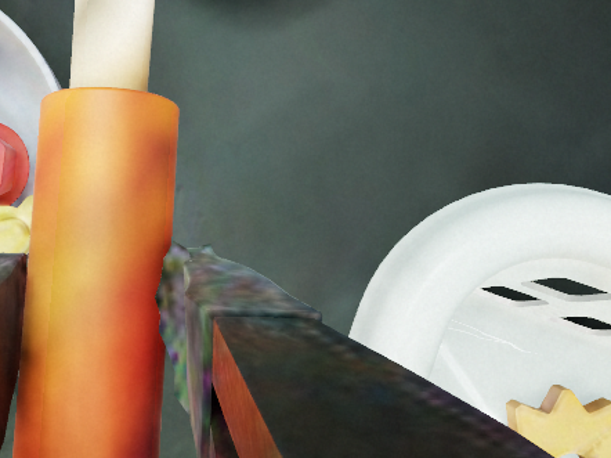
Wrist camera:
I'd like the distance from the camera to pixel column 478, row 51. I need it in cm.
29.7
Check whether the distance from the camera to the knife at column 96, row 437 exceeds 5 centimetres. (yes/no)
yes
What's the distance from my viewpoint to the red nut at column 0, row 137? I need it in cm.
27.0
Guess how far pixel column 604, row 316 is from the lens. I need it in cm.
24.0
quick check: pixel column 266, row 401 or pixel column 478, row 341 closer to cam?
pixel column 266, row 401
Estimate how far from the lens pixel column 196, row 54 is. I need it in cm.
28.6
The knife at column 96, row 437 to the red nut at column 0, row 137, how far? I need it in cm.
20.0
